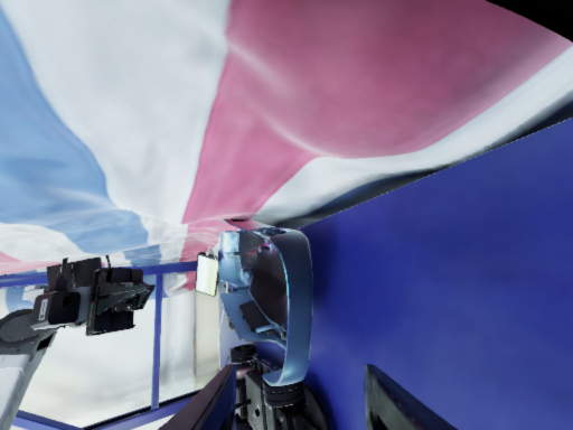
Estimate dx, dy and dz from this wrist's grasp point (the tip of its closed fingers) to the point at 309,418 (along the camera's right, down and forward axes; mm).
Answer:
(17, 126, 121)

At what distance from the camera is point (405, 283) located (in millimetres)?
133

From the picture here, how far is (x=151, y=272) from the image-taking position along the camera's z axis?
0.647 m

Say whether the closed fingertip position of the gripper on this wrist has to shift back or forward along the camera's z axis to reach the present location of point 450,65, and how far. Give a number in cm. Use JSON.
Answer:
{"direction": "back", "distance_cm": 4.1}

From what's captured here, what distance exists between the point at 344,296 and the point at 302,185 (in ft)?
0.327

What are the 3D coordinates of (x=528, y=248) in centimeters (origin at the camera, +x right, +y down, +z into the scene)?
(9.6, 1.3, 8.7)

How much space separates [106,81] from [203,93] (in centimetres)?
3.5

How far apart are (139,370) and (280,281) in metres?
0.692

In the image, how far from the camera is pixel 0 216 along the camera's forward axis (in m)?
0.154

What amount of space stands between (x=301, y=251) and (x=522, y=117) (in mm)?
124

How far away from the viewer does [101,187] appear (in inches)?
5.81

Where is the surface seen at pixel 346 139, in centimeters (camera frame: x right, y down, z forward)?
(2.4, -3.0, 8.7)

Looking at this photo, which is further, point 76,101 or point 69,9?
point 76,101

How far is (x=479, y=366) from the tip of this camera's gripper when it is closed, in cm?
8.6

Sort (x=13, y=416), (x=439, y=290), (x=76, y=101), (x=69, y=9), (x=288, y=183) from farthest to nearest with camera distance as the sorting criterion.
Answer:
(x=13, y=416)
(x=288, y=183)
(x=439, y=290)
(x=76, y=101)
(x=69, y=9)

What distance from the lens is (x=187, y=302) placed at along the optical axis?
757mm

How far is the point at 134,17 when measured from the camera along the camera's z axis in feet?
0.213

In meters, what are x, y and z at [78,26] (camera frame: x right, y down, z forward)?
(-0.064, -0.058, 0.067)

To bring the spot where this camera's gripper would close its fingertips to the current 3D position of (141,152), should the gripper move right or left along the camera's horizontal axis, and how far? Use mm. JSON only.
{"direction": "left", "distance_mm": 92}

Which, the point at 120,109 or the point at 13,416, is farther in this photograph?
the point at 13,416

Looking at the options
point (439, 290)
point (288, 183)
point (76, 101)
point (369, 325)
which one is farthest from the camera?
point (288, 183)

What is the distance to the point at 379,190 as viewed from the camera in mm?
217

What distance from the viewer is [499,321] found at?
0.094 metres

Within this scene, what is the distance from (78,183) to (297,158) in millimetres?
143

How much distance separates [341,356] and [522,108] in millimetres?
192

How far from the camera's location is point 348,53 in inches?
1.83
